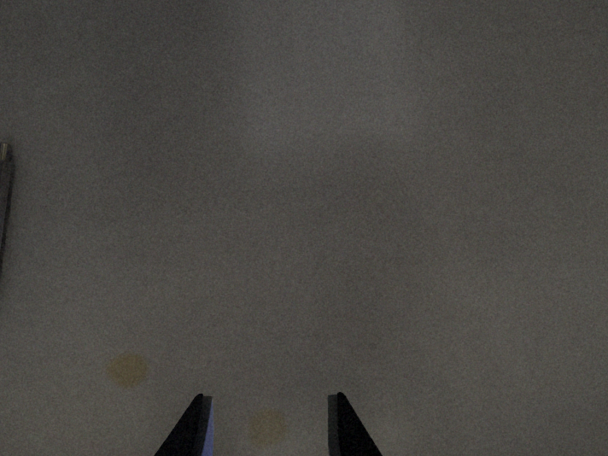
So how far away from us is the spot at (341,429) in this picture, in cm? 9.4
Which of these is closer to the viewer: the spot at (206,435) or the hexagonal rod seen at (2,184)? spot at (206,435)
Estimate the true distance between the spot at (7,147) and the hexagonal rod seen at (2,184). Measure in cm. 1.1
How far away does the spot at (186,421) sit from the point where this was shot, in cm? 9.8
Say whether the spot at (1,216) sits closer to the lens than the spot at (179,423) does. no
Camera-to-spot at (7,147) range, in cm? 16.5
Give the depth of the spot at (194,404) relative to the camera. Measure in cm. 10.2
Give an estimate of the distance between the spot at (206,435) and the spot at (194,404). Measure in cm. 0.8
